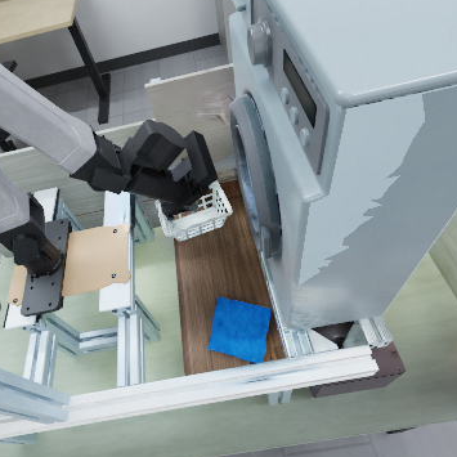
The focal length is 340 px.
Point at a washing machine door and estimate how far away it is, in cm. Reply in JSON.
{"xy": [256, 186], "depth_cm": 42.8}
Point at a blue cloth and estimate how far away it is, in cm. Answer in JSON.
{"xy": [247, 339], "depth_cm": 60.7}
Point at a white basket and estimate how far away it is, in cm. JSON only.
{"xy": [211, 213], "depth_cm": 78.9}
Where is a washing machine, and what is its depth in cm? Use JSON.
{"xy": [425, 45], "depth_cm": 23.0}
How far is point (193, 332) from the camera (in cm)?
63.7
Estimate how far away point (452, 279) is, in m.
0.714
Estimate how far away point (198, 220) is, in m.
0.783
